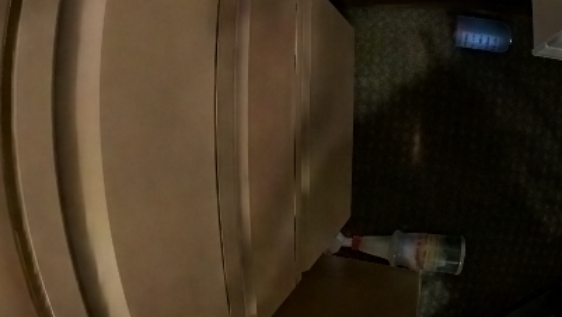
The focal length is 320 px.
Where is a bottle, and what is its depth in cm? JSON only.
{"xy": [450, 258], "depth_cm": 61.6}
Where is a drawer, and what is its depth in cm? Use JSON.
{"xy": [243, 131], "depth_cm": 25.8}
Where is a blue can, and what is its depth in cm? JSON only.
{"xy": [485, 30], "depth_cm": 54.2}
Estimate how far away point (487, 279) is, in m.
0.67
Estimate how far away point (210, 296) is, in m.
0.21
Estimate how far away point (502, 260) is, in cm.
65.6
